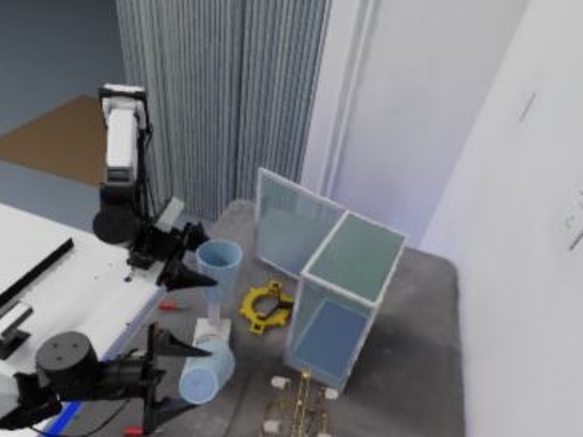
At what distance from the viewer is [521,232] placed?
0.84m

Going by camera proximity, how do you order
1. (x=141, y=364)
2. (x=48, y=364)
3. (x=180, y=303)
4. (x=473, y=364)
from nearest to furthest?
(x=48, y=364) → (x=141, y=364) → (x=473, y=364) → (x=180, y=303)

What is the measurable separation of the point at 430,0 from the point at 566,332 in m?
1.29

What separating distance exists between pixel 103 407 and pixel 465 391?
2.553 feet

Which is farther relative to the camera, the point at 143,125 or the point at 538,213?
the point at 143,125

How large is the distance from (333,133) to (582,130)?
3.922ft

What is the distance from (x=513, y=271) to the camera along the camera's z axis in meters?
0.82

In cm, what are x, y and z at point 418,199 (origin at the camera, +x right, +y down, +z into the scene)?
(63.8, -9.5, 189.2)

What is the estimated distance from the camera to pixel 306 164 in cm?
197.5

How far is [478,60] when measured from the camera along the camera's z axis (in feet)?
4.82

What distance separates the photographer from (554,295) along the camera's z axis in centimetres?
62.7

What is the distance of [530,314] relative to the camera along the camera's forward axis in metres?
0.69

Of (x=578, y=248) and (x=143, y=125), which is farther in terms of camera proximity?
(x=143, y=125)

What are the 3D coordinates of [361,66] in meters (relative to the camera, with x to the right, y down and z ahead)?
(0.299, -0.616, 1.629)

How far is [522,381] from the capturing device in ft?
2.12

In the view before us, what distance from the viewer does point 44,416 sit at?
0.61 meters

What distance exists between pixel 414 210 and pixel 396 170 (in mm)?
240
